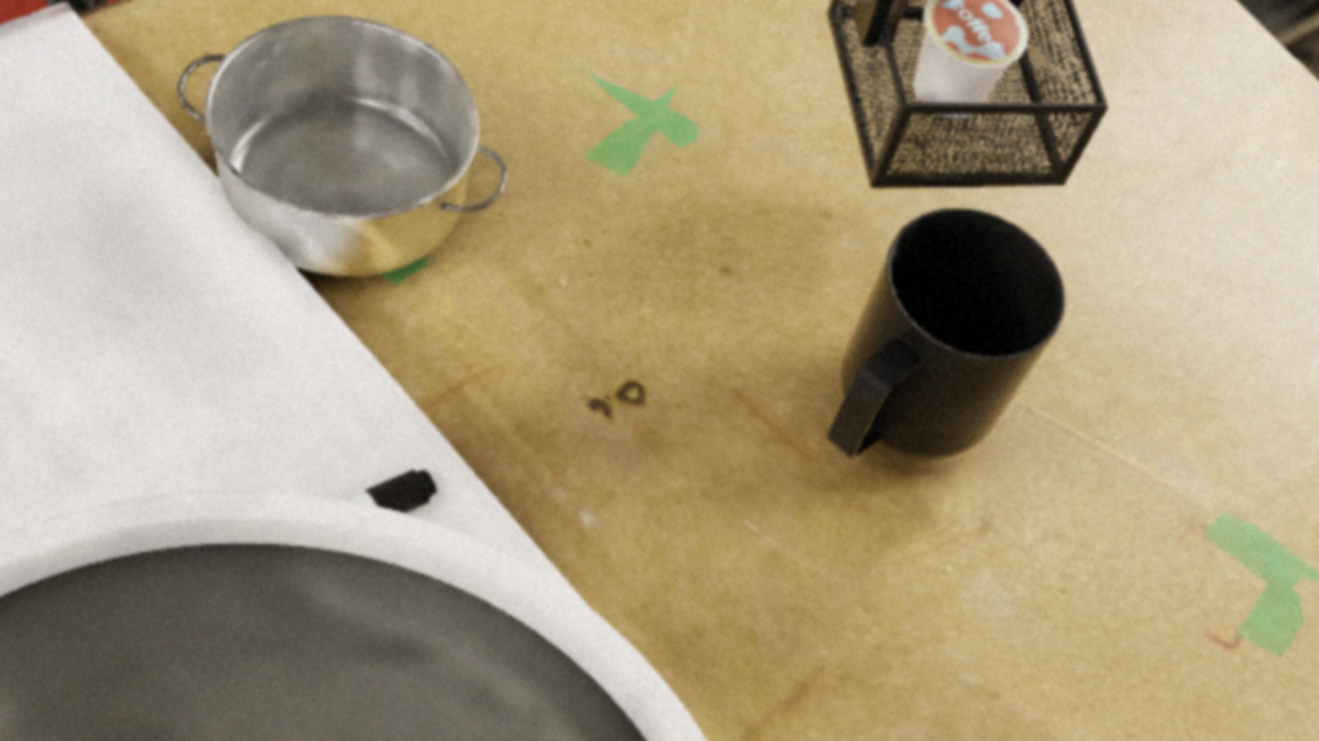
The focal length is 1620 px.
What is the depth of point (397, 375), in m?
0.744
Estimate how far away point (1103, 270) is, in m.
0.871
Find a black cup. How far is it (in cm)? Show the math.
Pixel: (1002, 296)
Opposite edges: (897, 463), (1004, 218)
Apparent size = sqrt((1004 - 897)**2 + (463 - 218)**2) = 267 px
Actual size ~ 12.2 cm
Depth = focal length * actual size / apparent size = 1620 * 12.2 / 267 = 74.0 cm
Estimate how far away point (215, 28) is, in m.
0.814
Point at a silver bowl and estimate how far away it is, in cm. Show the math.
Pixel: (385, 140)
Opposite edges: (287, 20), (406, 264)
Apparent size = sqrt((406 - 287)**2 + (264 - 20)**2) = 271 px
Actual size ~ 12.8 cm
Depth = focal length * actual size / apparent size = 1620 * 12.8 / 271 = 76.5 cm
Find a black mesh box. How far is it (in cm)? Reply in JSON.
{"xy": [1053, 158], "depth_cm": 79.2}
